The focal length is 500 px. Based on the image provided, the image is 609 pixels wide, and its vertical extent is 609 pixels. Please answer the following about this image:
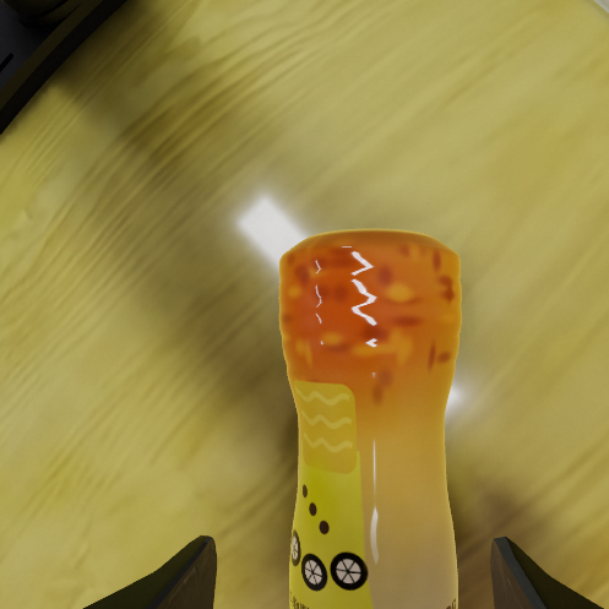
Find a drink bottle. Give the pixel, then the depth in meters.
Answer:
(357, 494), 0.152 meters

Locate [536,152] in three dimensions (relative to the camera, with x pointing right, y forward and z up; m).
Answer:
(0.106, 0.205, 0.071)

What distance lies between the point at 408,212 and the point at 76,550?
9.94 inches

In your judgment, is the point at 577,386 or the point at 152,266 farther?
the point at 152,266

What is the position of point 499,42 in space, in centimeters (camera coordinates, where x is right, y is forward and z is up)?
(9.4, 21.0, 13.2)

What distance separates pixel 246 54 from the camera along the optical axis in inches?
9.09

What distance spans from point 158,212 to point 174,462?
121 mm

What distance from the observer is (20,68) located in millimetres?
226

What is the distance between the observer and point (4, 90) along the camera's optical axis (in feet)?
0.752

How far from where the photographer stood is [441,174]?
21.2 cm

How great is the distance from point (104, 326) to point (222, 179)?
9.3cm

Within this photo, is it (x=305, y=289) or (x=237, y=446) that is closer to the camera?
(x=305, y=289)

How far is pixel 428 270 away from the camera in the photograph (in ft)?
0.499

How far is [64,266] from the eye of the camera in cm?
24.3

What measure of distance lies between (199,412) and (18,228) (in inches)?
5.83

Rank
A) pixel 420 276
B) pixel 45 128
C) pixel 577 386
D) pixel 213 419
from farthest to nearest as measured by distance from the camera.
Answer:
1. pixel 45 128
2. pixel 213 419
3. pixel 577 386
4. pixel 420 276

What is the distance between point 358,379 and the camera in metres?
0.151

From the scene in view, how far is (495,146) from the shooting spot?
0.683 feet
